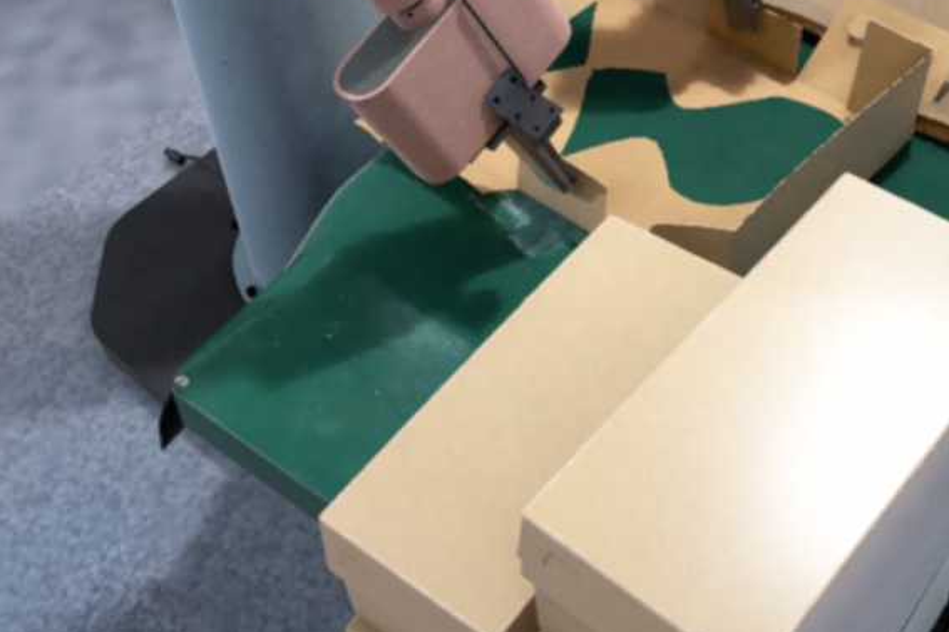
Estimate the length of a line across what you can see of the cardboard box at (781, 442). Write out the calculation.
True size: about 14.0 cm
Opposite edges: (666, 359), (923, 545)
Size in pixels = sqrt((923 - 666)^2 + (545 - 359)^2) = 317 px
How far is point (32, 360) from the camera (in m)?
1.319
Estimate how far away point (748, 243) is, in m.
0.908
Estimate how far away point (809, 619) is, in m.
0.497
